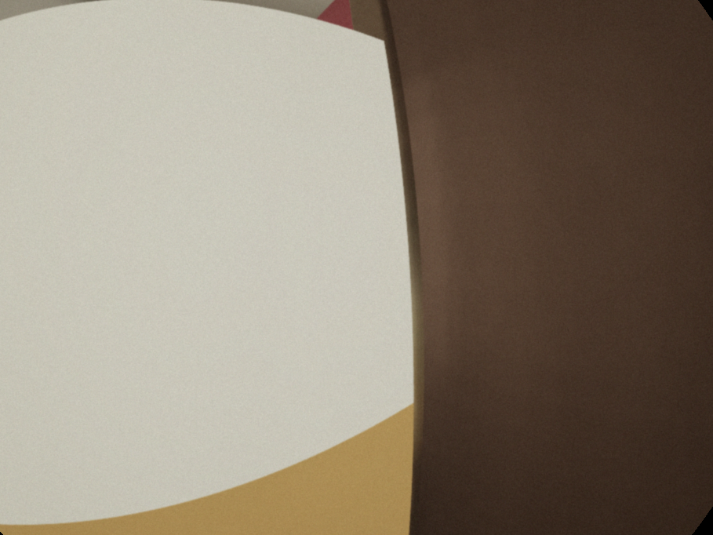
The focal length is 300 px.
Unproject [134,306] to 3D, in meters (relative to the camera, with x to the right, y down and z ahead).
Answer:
(-0.089, 0.016, 0.098)

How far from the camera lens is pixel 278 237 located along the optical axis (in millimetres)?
134

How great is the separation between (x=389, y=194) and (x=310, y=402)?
0.412 ft

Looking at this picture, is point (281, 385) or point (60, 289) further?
point (281, 385)

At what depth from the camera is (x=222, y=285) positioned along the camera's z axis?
120 mm

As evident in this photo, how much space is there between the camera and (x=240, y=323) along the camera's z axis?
0.414 feet

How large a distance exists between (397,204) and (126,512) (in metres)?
0.236

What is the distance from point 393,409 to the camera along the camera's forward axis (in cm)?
19.0

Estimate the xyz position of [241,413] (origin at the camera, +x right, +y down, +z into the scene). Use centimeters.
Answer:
(-5.5, 7.1, 12.7)

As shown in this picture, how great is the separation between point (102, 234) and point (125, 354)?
50 mm

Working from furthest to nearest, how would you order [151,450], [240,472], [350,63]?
[350,63] > [240,472] > [151,450]

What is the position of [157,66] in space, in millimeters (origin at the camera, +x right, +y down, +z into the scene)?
(-86, -88, 90)

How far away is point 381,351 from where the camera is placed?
0.585 feet

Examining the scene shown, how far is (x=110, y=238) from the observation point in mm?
90

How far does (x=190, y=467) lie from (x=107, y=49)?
0.199 m

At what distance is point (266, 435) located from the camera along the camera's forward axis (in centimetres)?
13.5

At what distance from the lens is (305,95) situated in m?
0.136

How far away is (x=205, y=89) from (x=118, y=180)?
55 millimetres

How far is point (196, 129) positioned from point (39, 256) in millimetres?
86

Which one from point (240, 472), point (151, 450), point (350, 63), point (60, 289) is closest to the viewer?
point (60, 289)

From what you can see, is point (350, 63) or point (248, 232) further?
point (350, 63)

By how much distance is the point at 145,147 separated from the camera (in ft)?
0.311
